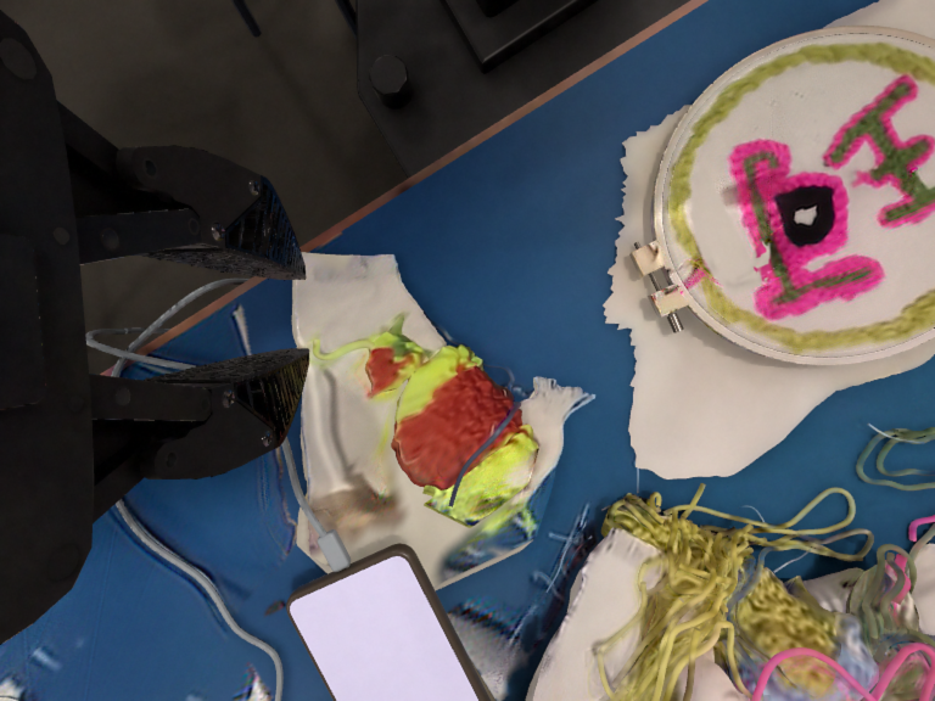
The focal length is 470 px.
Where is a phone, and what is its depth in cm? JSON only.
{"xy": [401, 645], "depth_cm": 24.2}
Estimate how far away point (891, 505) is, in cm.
25.6
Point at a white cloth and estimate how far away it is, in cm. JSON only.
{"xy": [575, 649], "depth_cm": 23.9}
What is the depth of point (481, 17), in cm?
63.6
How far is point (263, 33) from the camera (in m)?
0.970
